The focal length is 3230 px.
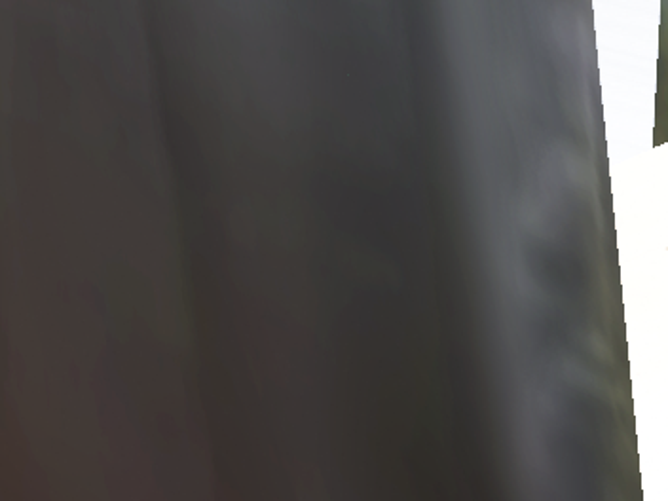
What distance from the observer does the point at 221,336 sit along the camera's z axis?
1.540 meters

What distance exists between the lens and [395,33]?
1.322 m

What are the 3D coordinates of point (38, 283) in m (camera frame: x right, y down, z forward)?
(-0.147, 0.017, 1.614)

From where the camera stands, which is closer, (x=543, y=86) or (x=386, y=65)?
(x=543, y=86)

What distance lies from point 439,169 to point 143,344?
0.929 feet

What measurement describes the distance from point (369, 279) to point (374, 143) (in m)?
0.080

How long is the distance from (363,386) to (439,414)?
45mm

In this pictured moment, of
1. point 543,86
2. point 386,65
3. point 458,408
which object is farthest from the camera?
point 458,408

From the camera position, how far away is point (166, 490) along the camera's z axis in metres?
1.616

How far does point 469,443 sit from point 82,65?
26.5 cm

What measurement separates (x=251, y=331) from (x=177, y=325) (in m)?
0.054

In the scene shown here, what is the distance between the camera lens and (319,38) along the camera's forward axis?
1367 mm

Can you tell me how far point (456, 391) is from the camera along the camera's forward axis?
56.17 inches

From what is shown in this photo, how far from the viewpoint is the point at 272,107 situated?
142.2 cm

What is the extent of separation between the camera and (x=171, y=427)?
1.594m

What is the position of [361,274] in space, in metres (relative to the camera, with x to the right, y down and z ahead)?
(0.012, 0.010, 1.430)

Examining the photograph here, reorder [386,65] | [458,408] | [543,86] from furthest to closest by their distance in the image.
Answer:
[458,408] → [386,65] → [543,86]

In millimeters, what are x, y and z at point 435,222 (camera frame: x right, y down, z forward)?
(43, -12, 1371)

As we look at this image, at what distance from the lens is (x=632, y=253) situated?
2360 millimetres

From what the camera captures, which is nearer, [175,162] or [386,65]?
[386,65]

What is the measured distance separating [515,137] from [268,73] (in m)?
0.175

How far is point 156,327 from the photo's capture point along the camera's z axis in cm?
157.1
